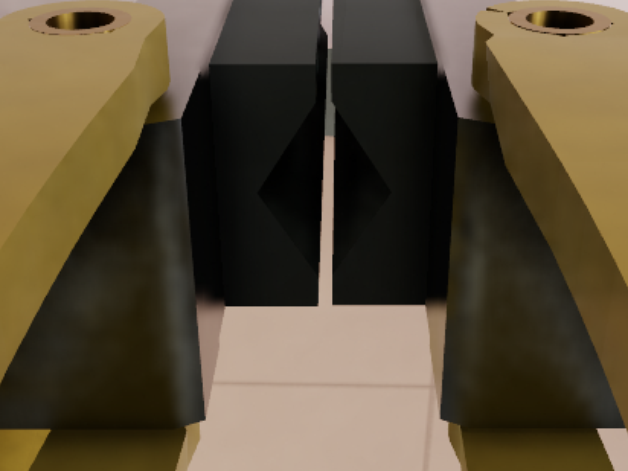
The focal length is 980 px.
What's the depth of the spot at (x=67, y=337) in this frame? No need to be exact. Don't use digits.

six centimetres

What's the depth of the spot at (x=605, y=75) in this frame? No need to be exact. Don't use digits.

five centimetres

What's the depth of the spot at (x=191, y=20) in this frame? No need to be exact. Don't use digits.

eight centimetres

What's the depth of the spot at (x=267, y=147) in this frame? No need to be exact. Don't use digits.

seven centimetres

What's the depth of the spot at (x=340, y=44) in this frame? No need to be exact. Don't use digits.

seven centimetres

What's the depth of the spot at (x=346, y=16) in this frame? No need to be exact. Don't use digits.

eight centimetres

